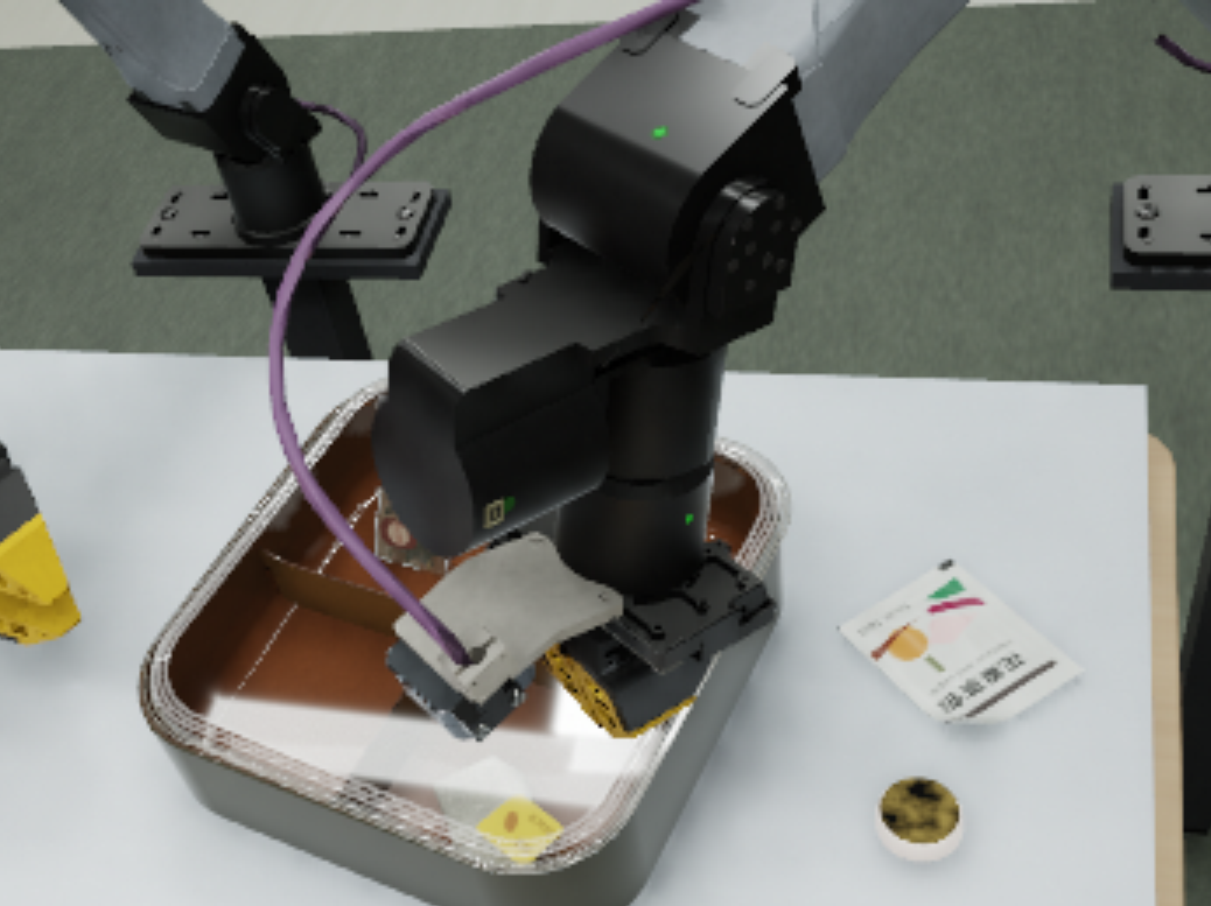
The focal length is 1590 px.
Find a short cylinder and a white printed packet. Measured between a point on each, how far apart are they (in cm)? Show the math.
Short cylinder: pixel (925, 802), depth ≈ 68.7 cm
White printed packet: pixel (932, 627), depth ≈ 75.6 cm
Offset across the image ≈ 7.5 cm
Depth offset = 75.6 - 68.7 = 6.9 cm
Distance = sqrt(offset across the image^2 + depth offset^2) = sqrt(7.5^2 + 6.9^2) = 10.2 cm
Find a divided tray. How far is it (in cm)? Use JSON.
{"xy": [400, 865], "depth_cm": 70.0}
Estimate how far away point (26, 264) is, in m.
2.202
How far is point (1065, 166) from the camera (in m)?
1.860
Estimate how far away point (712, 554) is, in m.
0.613
